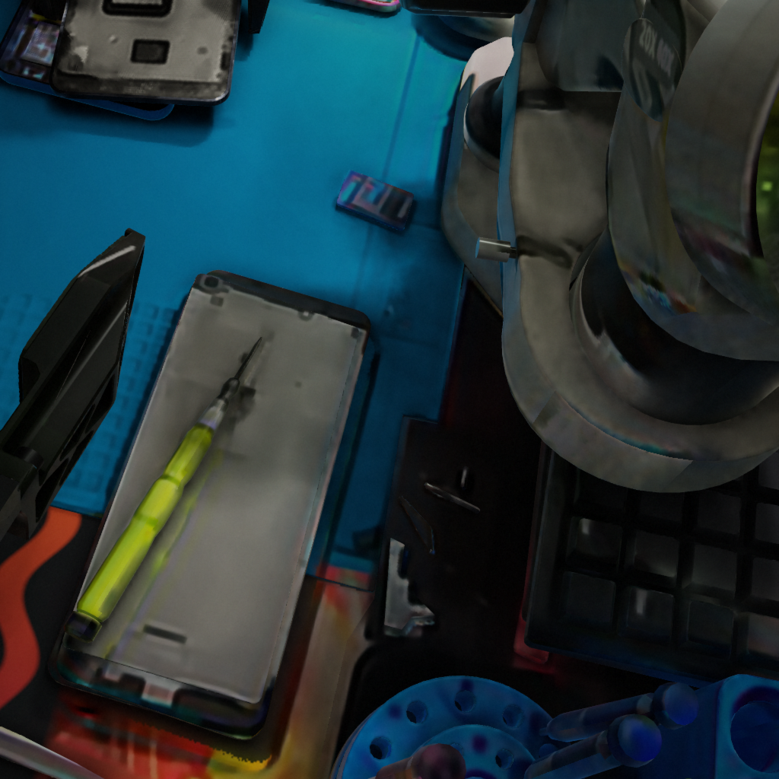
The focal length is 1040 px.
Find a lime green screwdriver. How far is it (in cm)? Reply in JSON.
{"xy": [148, 515], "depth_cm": 34.8}
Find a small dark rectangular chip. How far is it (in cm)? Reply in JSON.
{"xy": [362, 196], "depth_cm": 43.6}
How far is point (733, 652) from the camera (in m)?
0.327
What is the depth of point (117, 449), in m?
0.381
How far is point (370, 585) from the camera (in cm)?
37.3
